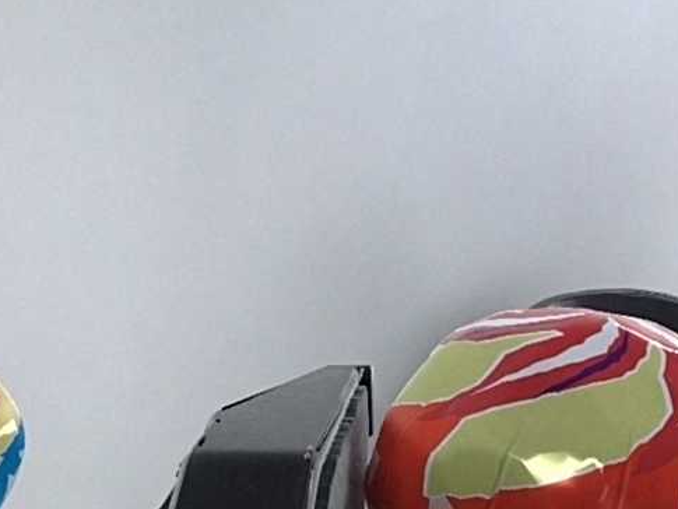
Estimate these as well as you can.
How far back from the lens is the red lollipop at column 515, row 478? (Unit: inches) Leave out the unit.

3.2

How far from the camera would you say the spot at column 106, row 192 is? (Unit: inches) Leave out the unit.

36.5

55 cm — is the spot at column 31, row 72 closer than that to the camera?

no

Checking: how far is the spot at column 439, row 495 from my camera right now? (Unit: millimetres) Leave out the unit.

84

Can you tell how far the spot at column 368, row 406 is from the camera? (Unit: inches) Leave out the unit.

4.1

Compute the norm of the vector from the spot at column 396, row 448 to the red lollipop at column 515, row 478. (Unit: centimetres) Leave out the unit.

0.9

